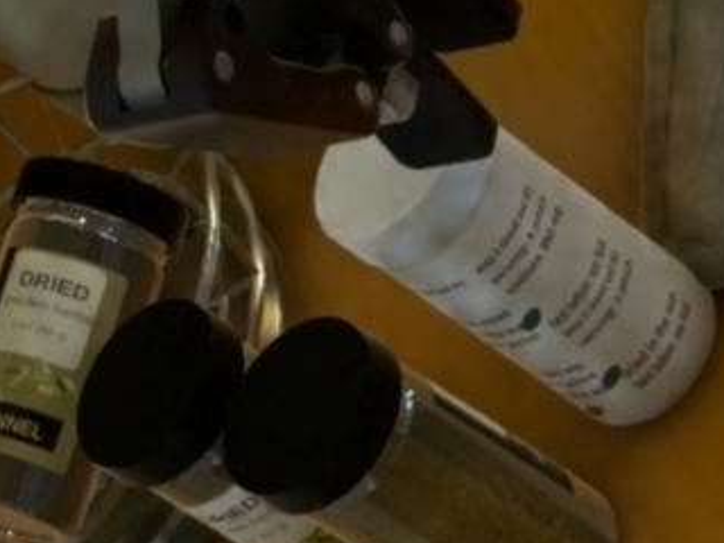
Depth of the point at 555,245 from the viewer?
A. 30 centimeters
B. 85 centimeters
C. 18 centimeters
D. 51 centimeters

B

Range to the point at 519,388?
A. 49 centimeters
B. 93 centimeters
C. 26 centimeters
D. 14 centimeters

B

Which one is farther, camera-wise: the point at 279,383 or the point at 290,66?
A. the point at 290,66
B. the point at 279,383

B

